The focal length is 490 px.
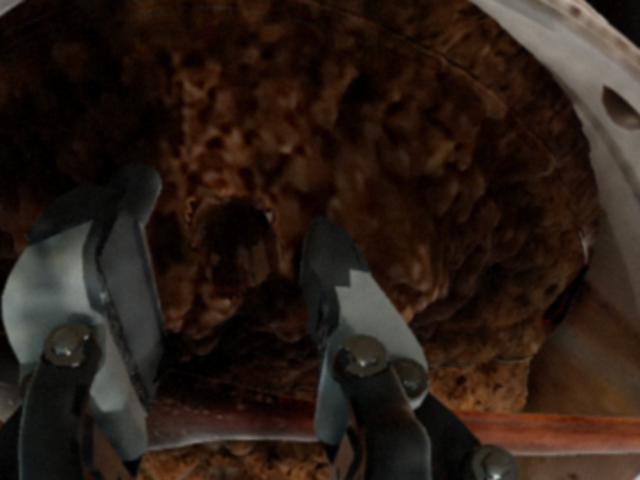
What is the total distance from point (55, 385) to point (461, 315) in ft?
0.59

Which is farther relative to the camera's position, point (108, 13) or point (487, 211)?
point (487, 211)

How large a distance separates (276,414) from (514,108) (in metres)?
0.12

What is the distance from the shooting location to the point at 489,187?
0.506 feet

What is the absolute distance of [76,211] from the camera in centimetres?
8.3

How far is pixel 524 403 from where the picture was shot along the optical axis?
248mm

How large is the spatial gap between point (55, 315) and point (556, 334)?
23.5 centimetres

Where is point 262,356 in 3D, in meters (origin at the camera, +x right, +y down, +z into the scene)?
(-0.020, 0.041, 0.167)

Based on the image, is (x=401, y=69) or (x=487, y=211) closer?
(x=401, y=69)

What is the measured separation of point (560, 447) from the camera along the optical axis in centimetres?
14.2

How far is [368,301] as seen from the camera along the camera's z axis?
0.10m

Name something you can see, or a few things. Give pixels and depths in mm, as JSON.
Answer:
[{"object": "wooden spoon", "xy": [507, 428], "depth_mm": 140}]

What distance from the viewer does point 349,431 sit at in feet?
0.26

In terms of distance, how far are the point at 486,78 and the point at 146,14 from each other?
8.9cm

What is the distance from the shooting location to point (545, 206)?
16.6cm

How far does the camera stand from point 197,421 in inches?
5.70

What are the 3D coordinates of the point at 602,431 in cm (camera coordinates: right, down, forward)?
(9.5, 6.3, 13.7)

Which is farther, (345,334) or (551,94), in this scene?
(551,94)
